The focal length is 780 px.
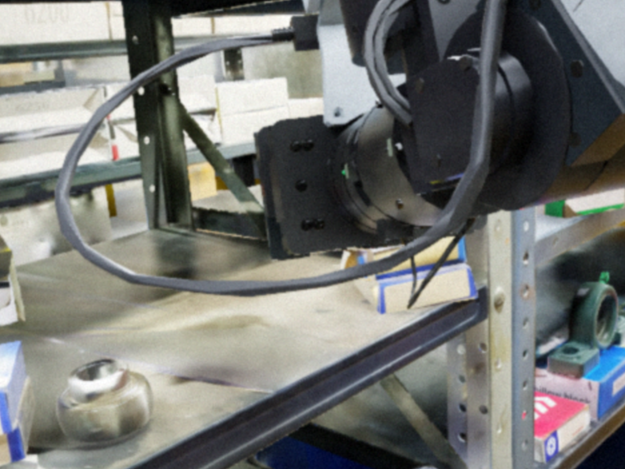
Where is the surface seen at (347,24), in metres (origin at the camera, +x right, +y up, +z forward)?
(0.013, 0.079, 0.296)

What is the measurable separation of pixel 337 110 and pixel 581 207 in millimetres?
377

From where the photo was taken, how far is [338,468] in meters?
1.087

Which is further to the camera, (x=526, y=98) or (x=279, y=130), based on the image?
(x=279, y=130)

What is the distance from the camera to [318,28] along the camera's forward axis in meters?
0.379

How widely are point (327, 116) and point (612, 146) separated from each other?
18.5cm

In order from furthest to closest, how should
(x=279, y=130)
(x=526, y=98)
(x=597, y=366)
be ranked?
(x=597, y=366) > (x=279, y=130) > (x=526, y=98)

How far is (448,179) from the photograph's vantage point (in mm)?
230

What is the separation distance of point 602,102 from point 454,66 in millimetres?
41

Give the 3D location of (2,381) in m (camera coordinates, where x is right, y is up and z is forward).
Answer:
(-0.143, -0.068, 0.351)

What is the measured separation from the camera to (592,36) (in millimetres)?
189

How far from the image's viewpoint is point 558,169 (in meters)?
0.203

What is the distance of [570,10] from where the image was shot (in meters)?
0.192

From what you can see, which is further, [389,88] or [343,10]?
[343,10]

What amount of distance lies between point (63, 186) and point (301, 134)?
0.128 meters

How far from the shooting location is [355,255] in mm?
526

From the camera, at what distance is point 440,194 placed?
0.905ft

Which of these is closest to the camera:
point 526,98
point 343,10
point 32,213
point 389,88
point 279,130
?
point 526,98

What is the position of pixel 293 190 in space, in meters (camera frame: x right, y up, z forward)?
(-0.009, 0.021, 0.371)

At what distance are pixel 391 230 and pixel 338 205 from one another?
0.042 m

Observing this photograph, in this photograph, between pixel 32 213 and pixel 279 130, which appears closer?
pixel 279 130

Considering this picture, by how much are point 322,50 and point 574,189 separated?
18.7 centimetres

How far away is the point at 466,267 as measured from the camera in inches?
20.83
